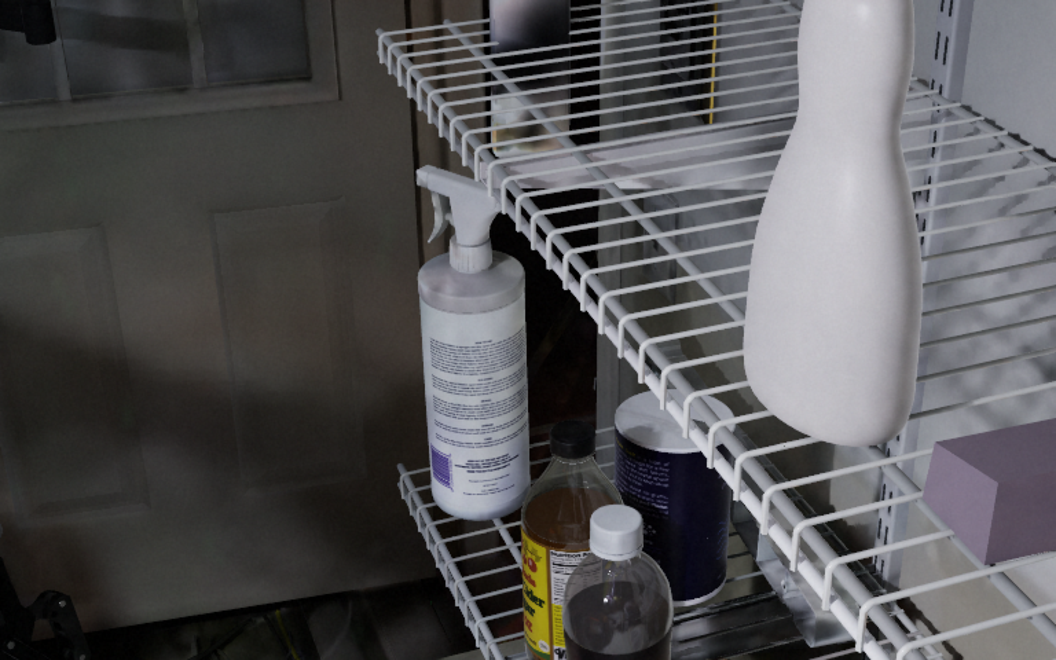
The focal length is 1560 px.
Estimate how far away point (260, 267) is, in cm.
245.9
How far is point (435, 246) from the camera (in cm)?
254.8
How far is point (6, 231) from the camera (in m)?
2.33
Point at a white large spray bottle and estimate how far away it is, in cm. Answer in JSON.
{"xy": [455, 384], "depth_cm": 118.3}
